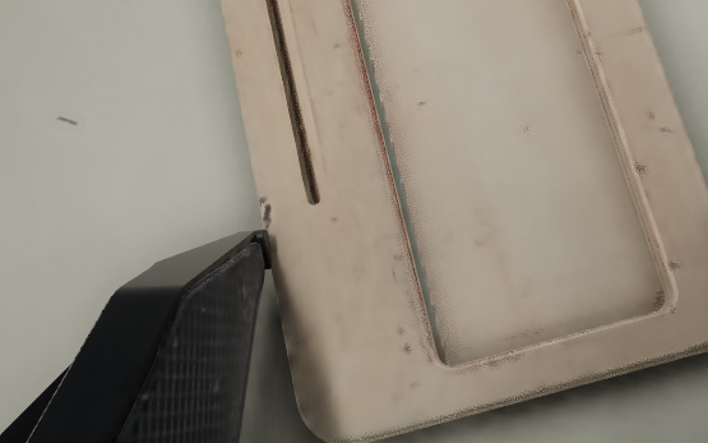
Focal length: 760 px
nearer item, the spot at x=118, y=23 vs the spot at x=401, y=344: the spot at x=401, y=344
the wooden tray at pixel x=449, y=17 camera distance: 12 cm
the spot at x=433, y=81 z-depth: 12 cm
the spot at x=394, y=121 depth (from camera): 12 cm
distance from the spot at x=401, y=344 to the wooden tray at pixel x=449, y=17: 5 cm
